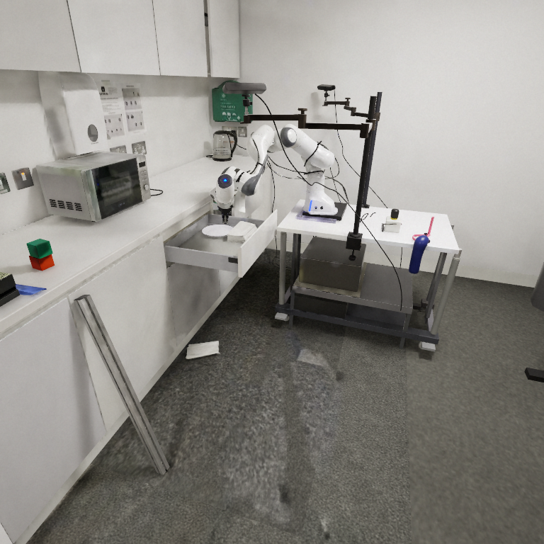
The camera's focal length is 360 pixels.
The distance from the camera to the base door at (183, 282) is seven feet.
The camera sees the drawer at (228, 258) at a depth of six feet.
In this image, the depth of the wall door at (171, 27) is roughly seven feet.
